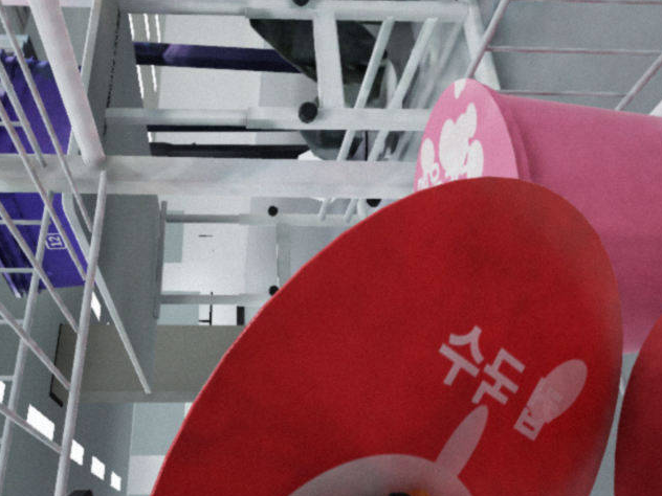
* **distance to the white wire rack at (x=245, y=182) minus distance to pixel (x=626, y=461):** 161 millimetres
* **pixel (x=265, y=195) depth:** 315 millimetres
* **depth order pixel (x=31, y=248) vs pixel (x=519, y=430) - farther:** pixel (x=31, y=248)
* **spatial distance pixel (x=89, y=94) to the white wire rack at (x=245, y=182):** 731 millimetres
* **nearer item, pixel (x=29, y=315) vs pixel (x=89, y=94):** pixel (x=29, y=315)
* **pixel (x=580, y=60) depth (from camera):** 957 millimetres
